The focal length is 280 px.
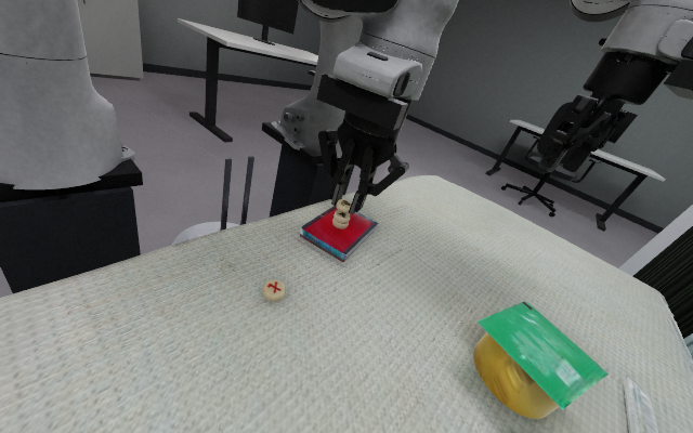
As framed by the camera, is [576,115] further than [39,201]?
Yes

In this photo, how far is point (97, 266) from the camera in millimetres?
424

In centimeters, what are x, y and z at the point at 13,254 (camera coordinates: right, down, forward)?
(-40.4, 4.7, 34.4)

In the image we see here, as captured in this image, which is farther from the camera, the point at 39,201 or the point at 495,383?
the point at 39,201

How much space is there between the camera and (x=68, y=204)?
35.6 centimetres

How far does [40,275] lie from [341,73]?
1.535ft

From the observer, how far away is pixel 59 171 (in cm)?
33.5

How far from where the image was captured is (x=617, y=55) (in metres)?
0.362

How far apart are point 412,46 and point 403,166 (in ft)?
0.435

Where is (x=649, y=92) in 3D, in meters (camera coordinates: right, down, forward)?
(0.386, -0.158, 0.361)

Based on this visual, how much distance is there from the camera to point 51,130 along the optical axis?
0.317 m

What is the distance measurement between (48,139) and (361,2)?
369 mm

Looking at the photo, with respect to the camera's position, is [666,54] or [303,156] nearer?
[666,54]

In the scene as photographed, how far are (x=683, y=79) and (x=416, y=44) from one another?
1.000 feet

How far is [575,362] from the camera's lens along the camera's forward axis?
285 millimetres

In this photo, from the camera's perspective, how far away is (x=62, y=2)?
0.285m

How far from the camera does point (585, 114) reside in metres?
0.367
